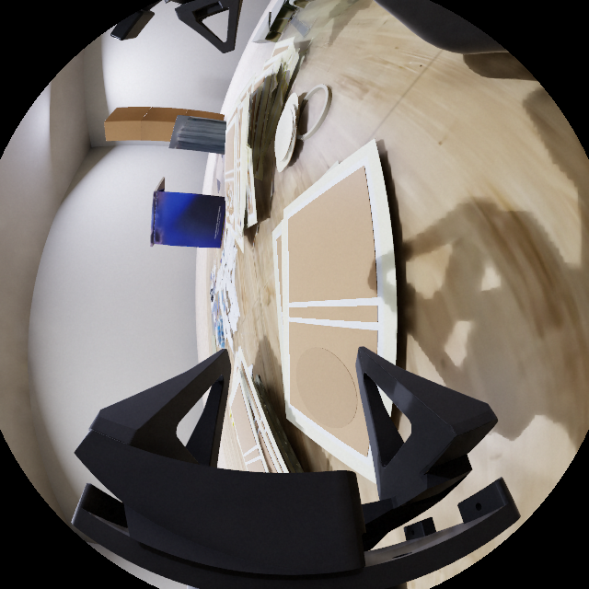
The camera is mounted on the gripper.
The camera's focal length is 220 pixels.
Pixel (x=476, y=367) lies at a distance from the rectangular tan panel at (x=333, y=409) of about five inches.
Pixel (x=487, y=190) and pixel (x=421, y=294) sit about three inches from each other.
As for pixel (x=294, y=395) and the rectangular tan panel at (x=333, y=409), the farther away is pixel (x=294, y=395).
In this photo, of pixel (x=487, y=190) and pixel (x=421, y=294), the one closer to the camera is pixel (x=487, y=190).
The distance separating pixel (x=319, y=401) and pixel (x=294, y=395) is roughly two inches.
